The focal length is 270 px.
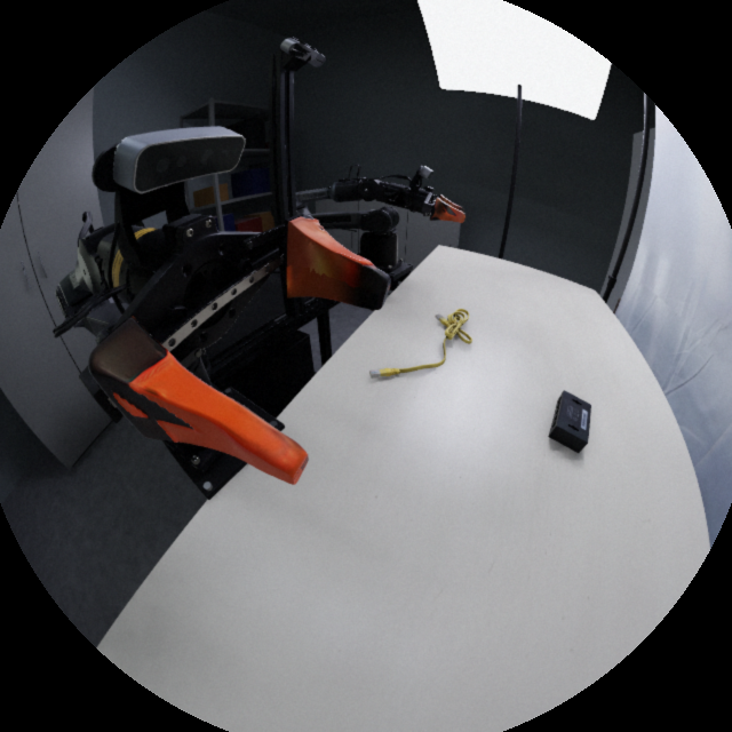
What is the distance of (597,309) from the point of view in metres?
0.631

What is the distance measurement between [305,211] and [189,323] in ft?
2.288

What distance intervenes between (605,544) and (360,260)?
365 mm

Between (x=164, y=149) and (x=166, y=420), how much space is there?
113mm

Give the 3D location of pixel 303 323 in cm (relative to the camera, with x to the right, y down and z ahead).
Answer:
(-14.0, -9.6, 58.9)

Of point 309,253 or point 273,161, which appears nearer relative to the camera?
point 309,253

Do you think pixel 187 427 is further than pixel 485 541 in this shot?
No

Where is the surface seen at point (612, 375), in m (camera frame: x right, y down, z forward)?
(0.492, 0.019, 0.378)

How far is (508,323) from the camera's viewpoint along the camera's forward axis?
0.508 meters

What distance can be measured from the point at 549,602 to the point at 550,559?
0.146 ft

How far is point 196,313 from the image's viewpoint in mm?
110

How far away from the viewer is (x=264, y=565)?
17.8 centimetres

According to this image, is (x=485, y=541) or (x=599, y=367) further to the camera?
(x=599, y=367)

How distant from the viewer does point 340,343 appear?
1.748 meters

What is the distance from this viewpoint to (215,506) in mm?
216

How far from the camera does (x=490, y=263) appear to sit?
0.849 m

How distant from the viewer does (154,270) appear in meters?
0.096

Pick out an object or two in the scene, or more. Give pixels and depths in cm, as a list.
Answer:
- yellow cord [384,372]: 36.6 cm
- black network box [571,415]: 28.0 cm
